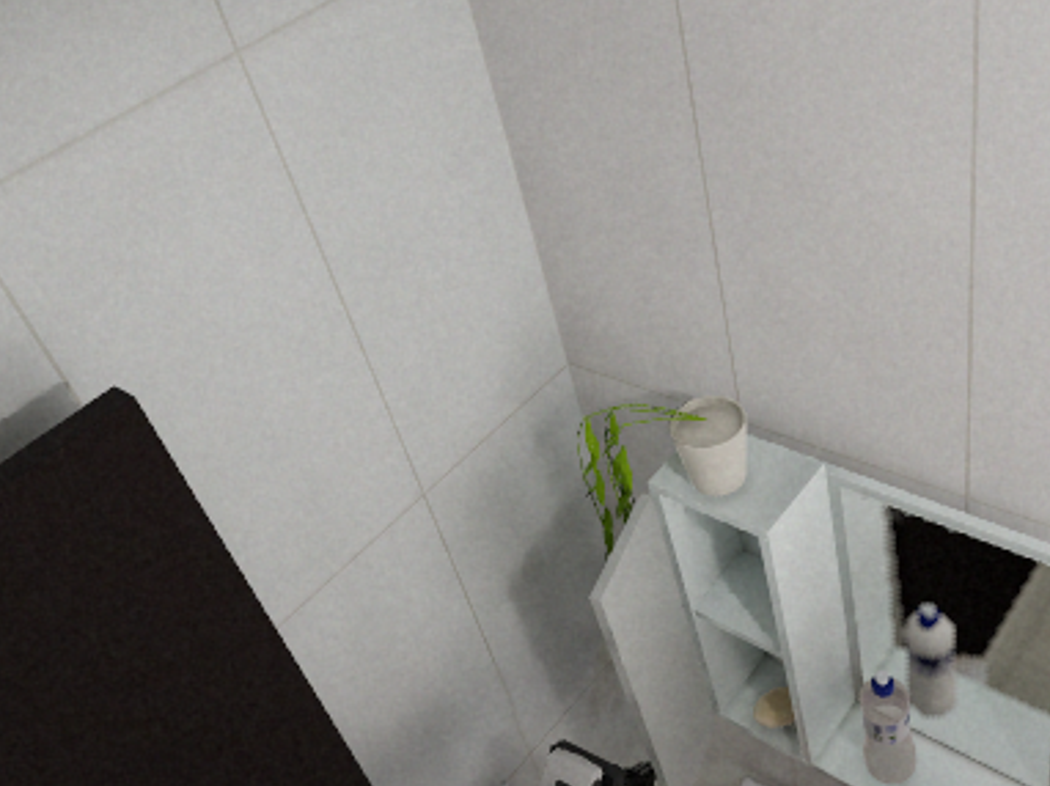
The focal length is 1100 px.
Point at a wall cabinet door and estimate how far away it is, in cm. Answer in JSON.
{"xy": [661, 660], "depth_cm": 131.8}
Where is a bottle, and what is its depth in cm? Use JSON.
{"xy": [889, 732], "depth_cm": 132.4}
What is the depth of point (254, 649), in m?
0.987
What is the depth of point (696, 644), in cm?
144.1
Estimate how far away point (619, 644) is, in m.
1.199
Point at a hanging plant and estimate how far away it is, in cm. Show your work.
Position in the image: (707, 432)
Edge pixels: (691, 401), (741, 486)
Span in the image = √((741 - 691)² + (486 - 401)²) = 99 px
Physical span ≈ 10.6 cm
Depth = focal length × physical span / span in the image = 1100 × 10.6 / 99 = 117.8 cm
